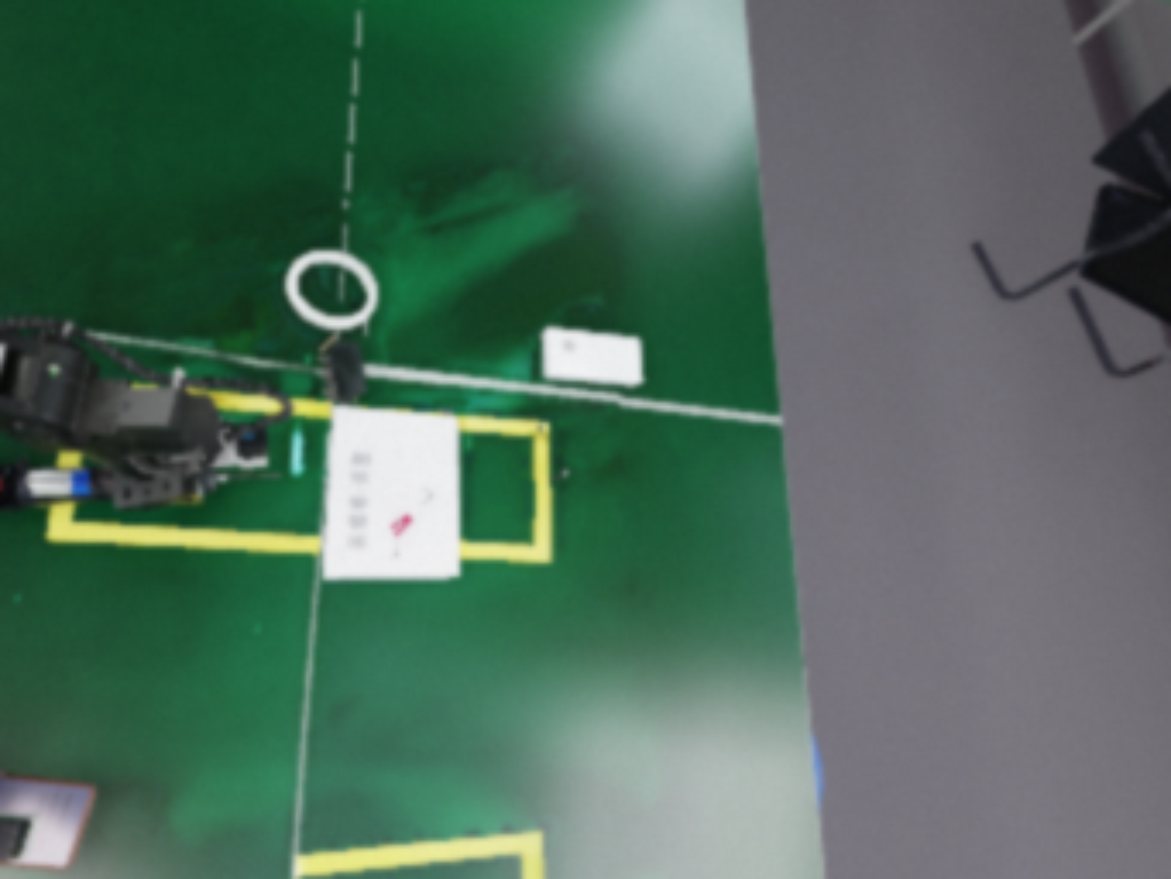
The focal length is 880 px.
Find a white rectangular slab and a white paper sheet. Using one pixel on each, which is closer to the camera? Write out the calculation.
White rectangular slab: at (571, 362), depth ≈ 120.3 cm
White paper sheet: at (376, 468), depth ≈ 106.7 cm
Depths: 106.7 < 120.3
Closer to the camera: white paper sheet
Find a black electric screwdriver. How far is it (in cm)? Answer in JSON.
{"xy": [18, 496], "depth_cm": 87.3}
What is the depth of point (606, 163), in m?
1.365
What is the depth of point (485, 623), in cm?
107.1
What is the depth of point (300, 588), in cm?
99.3
